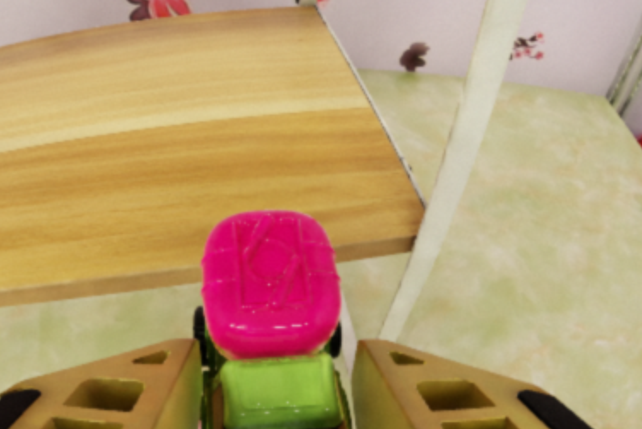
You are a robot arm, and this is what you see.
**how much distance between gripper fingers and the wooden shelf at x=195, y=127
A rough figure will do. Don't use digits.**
fourteen centimetres

